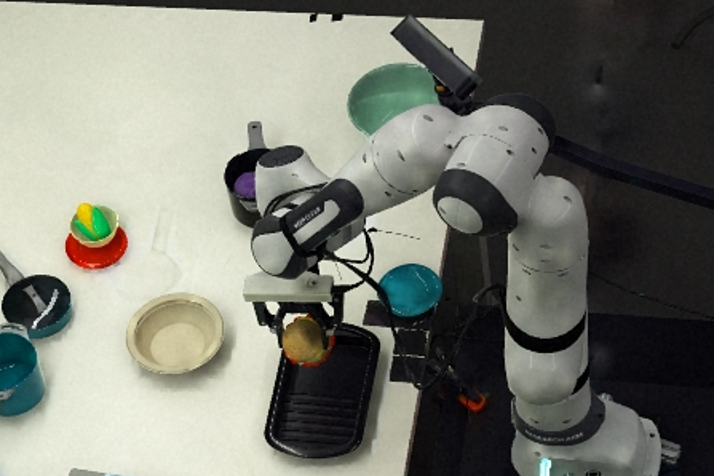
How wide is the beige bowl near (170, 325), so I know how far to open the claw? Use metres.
0.16 meters.

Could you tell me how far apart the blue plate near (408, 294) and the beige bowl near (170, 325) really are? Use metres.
0.39 meters.

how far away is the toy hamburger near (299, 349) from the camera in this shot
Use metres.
4.47 meters.

